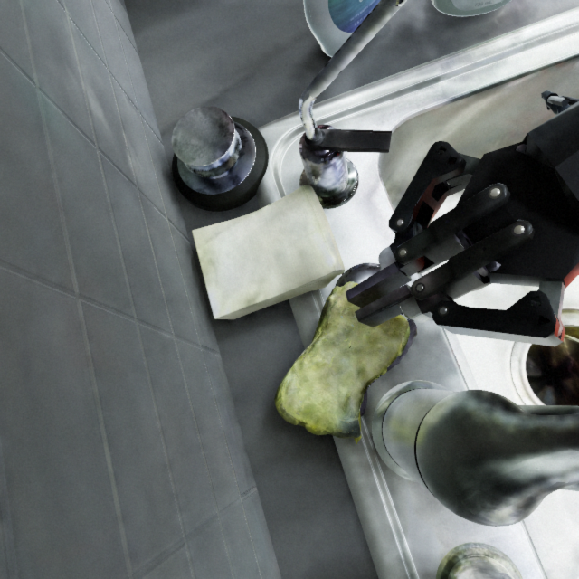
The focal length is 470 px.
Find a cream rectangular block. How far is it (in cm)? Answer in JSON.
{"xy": [276, 237], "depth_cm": 34.1}
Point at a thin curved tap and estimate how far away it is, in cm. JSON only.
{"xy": [361, 34], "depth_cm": 22.2}
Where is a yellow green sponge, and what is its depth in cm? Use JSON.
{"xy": [336, 346], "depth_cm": 32.3}
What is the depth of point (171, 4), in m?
0.451
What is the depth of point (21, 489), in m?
0.115
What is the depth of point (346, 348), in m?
0.322
